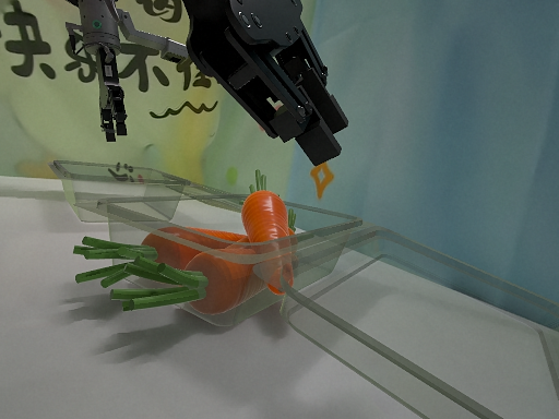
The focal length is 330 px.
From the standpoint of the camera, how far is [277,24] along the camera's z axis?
0.475 feet

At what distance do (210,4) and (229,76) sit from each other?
29 millimetres

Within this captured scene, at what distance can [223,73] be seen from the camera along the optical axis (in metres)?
0.135

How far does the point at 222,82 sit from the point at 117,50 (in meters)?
0.571

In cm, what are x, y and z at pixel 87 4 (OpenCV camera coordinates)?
(-31.6, -33.8, 55.1)

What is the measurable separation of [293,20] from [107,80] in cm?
52.3

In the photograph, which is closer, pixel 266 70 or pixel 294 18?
pixel 266 70

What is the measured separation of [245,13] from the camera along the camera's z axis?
12.2 cm

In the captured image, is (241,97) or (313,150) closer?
(241,97)

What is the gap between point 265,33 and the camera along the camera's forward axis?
5.17 inches

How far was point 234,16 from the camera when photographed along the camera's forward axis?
116 millimetres

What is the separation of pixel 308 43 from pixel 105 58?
1.702 ft

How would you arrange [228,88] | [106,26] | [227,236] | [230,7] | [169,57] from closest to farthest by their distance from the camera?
[230,7] < [228,88] < [227,236] < [106,26] < [169,57]

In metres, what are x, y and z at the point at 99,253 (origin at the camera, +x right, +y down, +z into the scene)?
(-0.114, 0.028, 0.212)

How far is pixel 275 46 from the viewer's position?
13.9 centimetres

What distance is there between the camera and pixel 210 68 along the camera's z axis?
0.131 m

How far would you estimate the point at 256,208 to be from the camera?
302mm
